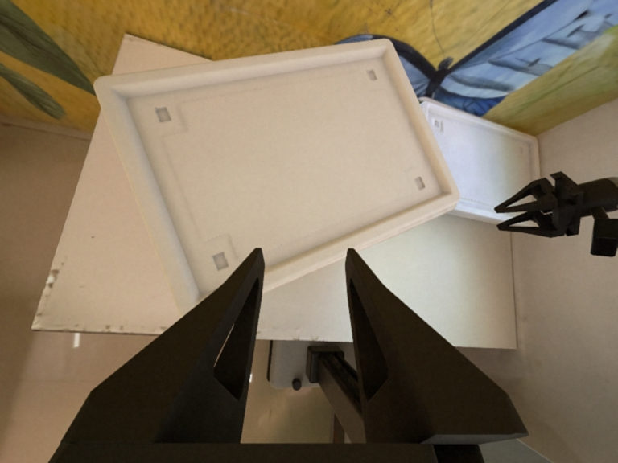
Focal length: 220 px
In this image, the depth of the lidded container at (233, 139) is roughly three hundred three millimetres.
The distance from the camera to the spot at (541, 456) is three hundred nineteen millimetres.
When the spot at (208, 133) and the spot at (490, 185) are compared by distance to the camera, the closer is the spot at (208, 133).
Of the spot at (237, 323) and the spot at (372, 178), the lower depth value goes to the spot at (237, 323).
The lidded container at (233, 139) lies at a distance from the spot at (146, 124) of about one hundred six millimetres.
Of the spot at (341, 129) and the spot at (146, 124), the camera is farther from the spot at (341, 129).
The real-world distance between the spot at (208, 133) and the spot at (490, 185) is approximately seven hundred eighty-five millimetres.
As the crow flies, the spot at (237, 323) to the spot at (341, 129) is three hundred thirty-two millimetres.
